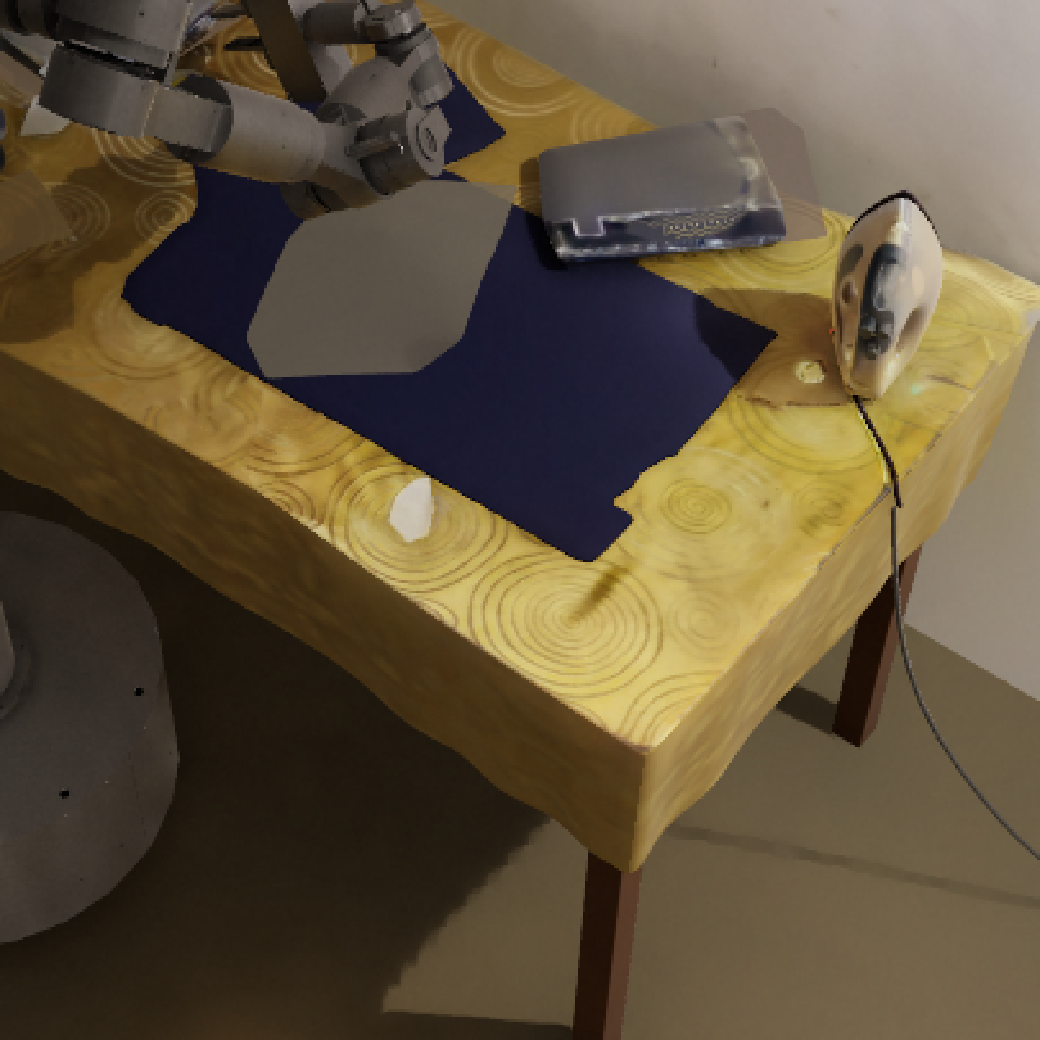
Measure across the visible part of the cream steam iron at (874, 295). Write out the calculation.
Physical size: about 10.8 cm
Opposite edges: (832, 295), (939, 295)
Size in the image = 939 - 832 = 107 px
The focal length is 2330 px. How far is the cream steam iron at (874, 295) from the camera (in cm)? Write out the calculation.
Distance = focal length * physical size / size in the image = 2330 * 10.8 / 107 = 235.2 cm
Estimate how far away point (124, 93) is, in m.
1.780
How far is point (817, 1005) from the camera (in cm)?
285.5
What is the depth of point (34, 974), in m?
2.859
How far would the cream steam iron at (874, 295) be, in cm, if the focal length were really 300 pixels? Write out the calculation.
Distance = focal length * physical size / size in the image = 300 * 10.8 / 107 = 30.3 cm
